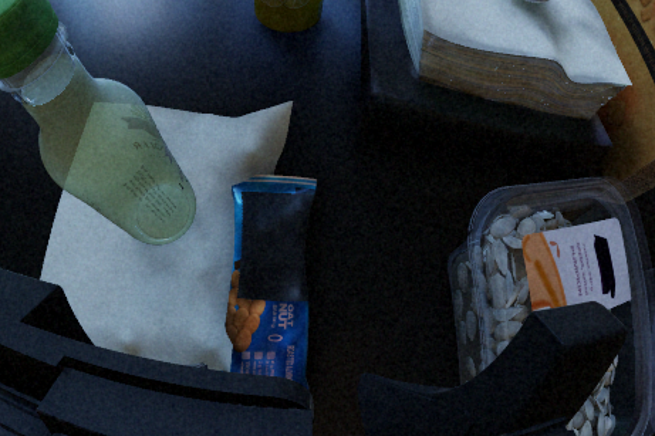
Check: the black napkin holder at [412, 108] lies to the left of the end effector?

No

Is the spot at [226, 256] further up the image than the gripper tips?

Yes

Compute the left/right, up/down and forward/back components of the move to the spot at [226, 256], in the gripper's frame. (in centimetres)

3.5 centimeters left, 2.6 centimeters up and 6.6 centimeters forward

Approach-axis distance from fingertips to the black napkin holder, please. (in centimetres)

10.1 centimeters

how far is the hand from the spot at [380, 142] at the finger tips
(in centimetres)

16.0 centimeters

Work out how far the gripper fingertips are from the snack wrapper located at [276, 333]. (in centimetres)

3.5 centimeters

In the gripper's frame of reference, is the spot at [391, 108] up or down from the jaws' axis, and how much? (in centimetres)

10.6 centimeters up

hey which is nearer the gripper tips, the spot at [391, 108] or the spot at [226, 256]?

The spot at [226, 256]

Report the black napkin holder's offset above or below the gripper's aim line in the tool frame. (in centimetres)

10.7 centimeters up

